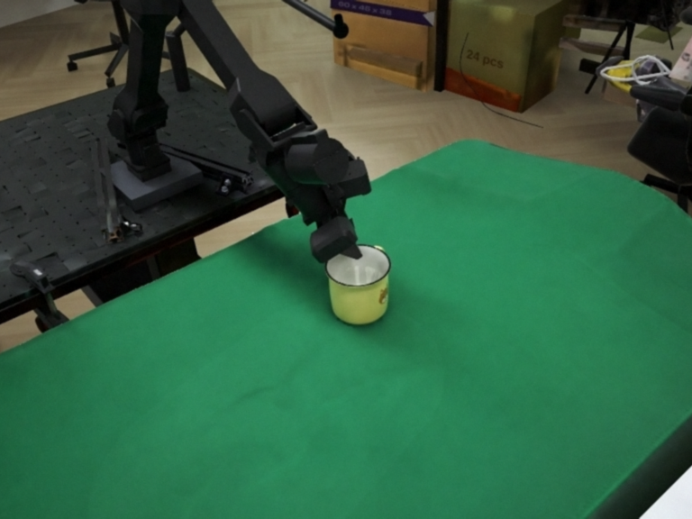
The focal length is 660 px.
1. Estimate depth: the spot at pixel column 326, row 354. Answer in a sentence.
The spot at pixel column 326, row 354 appears at a camera distance of 94.4cm.
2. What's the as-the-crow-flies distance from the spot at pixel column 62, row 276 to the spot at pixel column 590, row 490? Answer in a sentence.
From the spot at pixel column 62, row 276 to the spot at pixel column 590, row 490 it is 81.1cm.
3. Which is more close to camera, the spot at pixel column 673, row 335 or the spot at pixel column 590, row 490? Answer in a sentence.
Between the spot at pixel column 673, row 335 and the spot at pixel column 590, row 490, the one closer to the camera is the spot at pixel column 590, row 490.
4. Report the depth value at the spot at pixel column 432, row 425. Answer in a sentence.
Seen from the camera, the spot at pixel column 432, row 425 lies at a depth of 84.0cm.
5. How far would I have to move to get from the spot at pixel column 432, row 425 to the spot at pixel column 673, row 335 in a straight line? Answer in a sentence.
The straight-line distance between the spot at pixel column 432, row 425 and the spot at pixel column 673, row 335 is 38.7cm.
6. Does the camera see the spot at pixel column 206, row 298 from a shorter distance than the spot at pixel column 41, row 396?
nope
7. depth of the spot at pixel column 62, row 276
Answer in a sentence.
From where the picture was taken, the spot at pixel column 62, row 276 is about 103.4cm away.
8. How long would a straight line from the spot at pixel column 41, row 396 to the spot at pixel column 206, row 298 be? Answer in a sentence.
From the spot at pixel column 41, row 396 to the spot at pixel column 206, row 298 it is 27.0cm.
